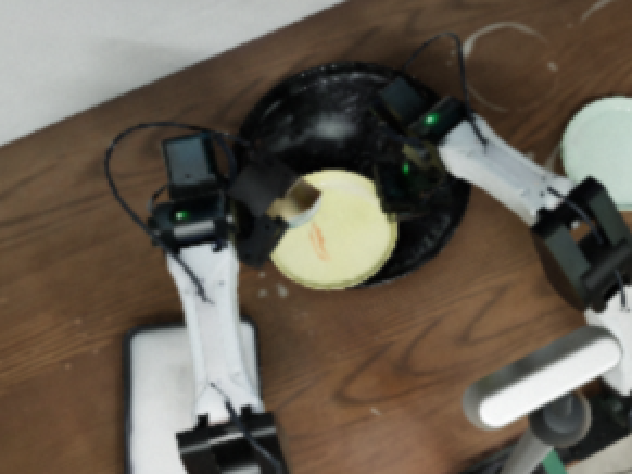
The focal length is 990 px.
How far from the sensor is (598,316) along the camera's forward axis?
1080 millimetres

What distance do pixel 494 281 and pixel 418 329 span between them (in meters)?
0.133

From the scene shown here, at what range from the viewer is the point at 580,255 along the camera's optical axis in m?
1.020

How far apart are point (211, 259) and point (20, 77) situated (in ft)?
1.861

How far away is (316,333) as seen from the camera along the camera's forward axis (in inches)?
56.79

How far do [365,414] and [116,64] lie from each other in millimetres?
620

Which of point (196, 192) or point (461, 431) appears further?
point (461, 431)

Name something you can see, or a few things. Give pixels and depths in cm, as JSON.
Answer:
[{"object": "pale green plate", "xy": [604, 138], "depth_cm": 148.3}]

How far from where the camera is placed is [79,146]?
155.6 centimetres

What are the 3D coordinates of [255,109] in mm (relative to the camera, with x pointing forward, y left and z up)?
(1526, 89, 192)

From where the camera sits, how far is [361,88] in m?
1.546

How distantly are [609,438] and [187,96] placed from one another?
809 mm

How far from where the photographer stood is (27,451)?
143.0 cm

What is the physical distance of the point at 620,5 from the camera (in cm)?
155.6

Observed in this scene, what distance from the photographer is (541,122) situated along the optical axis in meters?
1.508

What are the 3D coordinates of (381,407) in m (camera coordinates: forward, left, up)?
(1.404, -0.093, -0.240)
